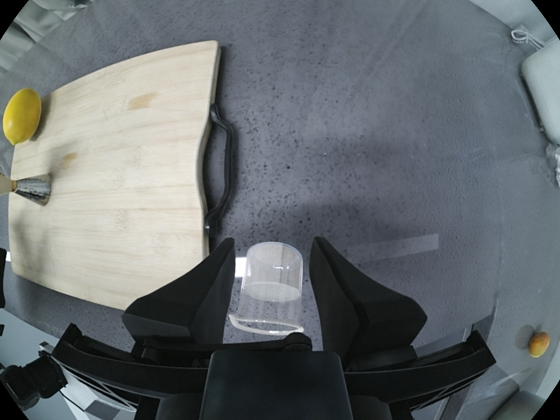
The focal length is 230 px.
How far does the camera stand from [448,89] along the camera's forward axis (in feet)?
0.67

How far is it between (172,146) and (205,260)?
128 millimetres

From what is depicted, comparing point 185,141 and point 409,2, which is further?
point 409,2

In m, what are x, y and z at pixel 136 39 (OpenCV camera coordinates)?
(-0.193, -0.229, 0.198)

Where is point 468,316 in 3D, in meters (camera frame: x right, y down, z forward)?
(0.243, 0.137, 0.196)

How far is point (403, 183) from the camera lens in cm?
19.8

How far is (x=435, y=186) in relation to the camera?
0.654 feet

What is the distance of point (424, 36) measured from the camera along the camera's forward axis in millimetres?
206

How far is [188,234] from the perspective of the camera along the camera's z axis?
173 mm

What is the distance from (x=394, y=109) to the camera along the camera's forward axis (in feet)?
0.66

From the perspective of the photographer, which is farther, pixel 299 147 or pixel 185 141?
pixel 299 147

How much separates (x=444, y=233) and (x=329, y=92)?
7.58 inches

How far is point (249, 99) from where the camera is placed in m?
0.20

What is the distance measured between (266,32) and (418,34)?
215 millimetres

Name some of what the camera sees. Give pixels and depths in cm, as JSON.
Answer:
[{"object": "clear beaker", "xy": [269, 280], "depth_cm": 14.0}, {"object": "silver metal jigger", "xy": [38, 193], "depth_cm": 15.2}]

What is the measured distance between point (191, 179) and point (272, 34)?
0.19 m

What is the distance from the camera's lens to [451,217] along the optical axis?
199 millimetres

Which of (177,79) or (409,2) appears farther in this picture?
(409,2)
